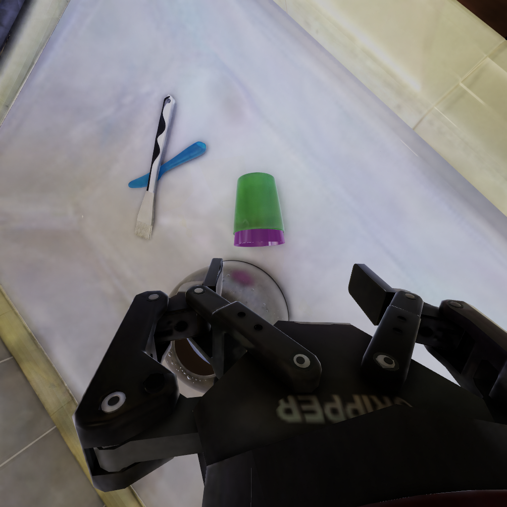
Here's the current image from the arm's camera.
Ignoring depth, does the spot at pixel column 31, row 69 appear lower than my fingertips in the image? no
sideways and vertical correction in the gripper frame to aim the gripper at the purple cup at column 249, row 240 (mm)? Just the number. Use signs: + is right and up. [-22, -35]
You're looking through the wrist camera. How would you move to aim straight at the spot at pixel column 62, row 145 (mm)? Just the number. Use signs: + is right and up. [-315, 86]
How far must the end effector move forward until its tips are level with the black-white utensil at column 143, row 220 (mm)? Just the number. 286
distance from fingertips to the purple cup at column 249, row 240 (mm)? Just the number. 159
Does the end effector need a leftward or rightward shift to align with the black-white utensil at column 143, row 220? left
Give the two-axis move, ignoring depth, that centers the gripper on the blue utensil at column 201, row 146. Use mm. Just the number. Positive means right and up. [-99, 85]
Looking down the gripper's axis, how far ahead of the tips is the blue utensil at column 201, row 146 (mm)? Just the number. 293
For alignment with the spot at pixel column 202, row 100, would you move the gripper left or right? left
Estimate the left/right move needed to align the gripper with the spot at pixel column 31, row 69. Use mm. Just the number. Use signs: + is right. -295
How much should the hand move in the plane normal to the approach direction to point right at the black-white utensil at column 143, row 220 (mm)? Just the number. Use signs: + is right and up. [-216, -40]
